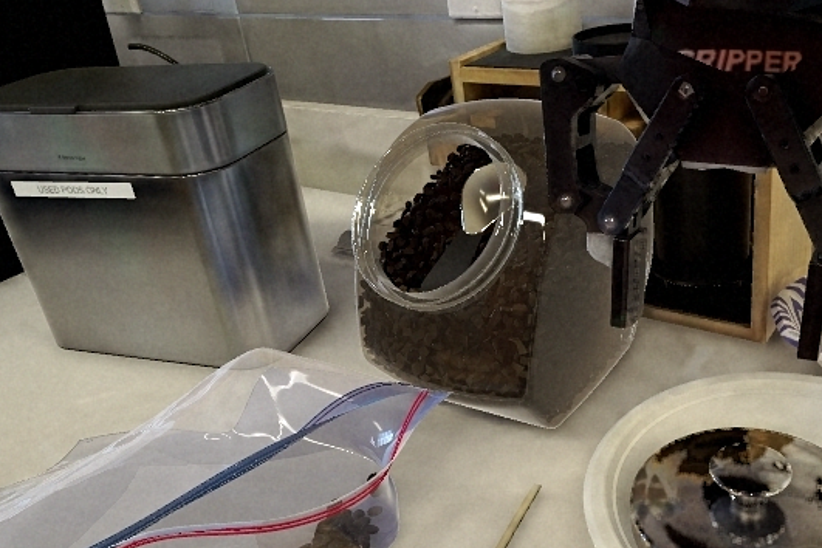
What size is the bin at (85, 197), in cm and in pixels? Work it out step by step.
Actual size: about 24.7 cm
Opposite edges: (110, 66), (178, 363)
Size in the image = sqrt((178 - 110)^2 + (363 - 66)^2) = 305 px
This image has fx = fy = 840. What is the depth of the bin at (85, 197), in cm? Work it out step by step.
Distance from the camera = focal length * actual size / size in the image = 840 * 24.7 / 305 = 68.0 cm
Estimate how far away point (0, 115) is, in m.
0.622
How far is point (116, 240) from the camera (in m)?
0.644
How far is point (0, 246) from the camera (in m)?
0.873
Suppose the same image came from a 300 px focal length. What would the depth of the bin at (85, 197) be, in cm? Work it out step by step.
Distance from the camera = focal length * actual size / size in the image = 300 * 24.7 / 305 = 24.3 cm
